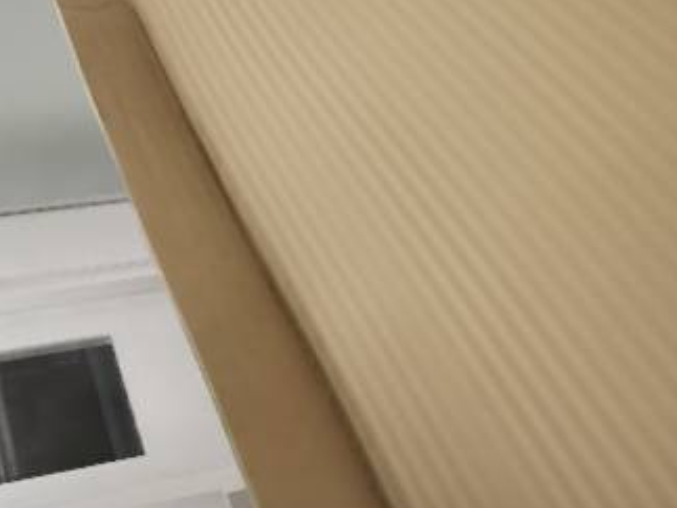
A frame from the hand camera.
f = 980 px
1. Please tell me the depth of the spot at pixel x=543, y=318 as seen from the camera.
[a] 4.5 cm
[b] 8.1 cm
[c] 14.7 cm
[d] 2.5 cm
c
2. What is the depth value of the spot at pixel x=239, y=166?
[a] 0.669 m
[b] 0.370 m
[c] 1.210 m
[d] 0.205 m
d
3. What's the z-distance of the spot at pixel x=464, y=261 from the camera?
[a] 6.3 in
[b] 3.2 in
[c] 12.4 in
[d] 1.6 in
a
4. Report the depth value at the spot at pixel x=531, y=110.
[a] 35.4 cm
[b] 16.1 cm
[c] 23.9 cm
b
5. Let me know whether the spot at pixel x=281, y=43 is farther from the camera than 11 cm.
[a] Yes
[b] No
a
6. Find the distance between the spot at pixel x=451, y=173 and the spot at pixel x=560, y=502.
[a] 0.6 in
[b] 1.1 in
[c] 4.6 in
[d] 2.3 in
d
